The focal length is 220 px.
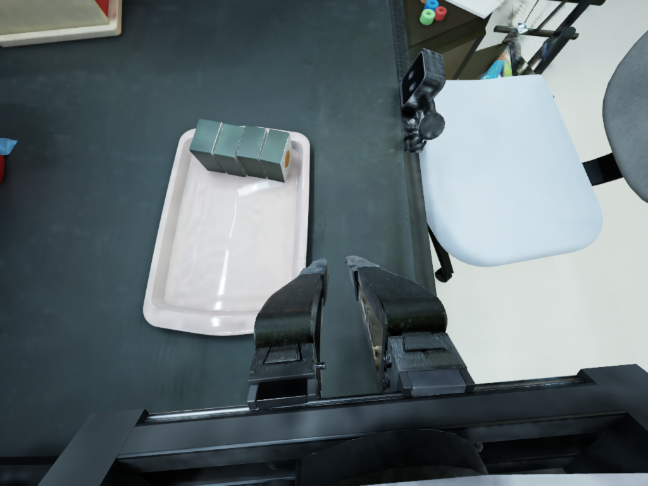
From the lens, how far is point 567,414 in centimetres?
5.2

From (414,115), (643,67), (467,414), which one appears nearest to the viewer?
(467,414)

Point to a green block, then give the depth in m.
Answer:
(250, 135), 0.224 m

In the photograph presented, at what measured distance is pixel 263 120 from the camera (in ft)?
0.91

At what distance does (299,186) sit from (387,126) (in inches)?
5.55

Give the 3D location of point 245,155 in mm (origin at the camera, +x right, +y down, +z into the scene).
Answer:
(-77, -86, 218)

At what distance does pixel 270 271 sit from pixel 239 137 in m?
0.14

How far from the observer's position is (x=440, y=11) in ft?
1.59

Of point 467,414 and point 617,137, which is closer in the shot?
point 467,414

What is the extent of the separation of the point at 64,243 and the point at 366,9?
0.50 meters

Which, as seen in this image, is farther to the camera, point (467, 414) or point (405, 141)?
point (405, 141)

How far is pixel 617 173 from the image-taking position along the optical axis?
0.54 metres

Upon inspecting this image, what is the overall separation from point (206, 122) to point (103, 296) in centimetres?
20.2

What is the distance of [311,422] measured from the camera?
0.06 metres

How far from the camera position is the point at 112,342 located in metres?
0.21

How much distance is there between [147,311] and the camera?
20.6 centimetres

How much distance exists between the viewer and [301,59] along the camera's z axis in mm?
304

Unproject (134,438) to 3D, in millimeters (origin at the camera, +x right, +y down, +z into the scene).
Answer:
(-47, 49, 55)
